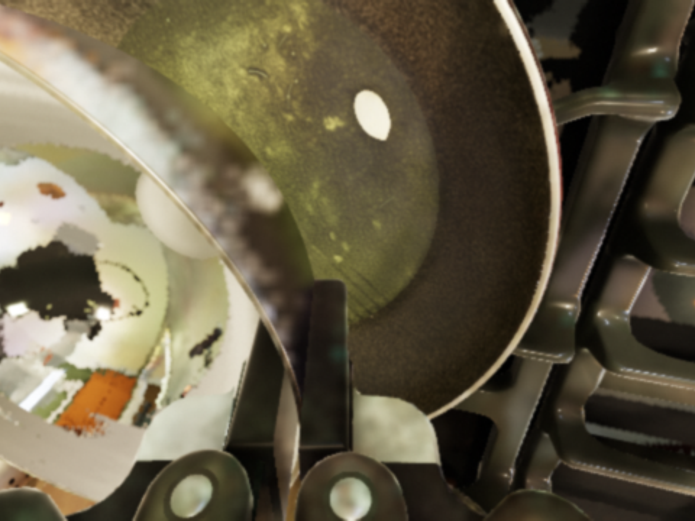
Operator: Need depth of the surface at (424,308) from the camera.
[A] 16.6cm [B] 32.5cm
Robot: A
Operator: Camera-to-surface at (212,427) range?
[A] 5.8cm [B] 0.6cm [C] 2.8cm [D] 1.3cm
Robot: A
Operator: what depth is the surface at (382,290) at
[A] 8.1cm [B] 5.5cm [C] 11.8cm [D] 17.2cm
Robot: D
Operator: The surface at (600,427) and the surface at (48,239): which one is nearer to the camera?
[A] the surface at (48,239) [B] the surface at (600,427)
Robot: A
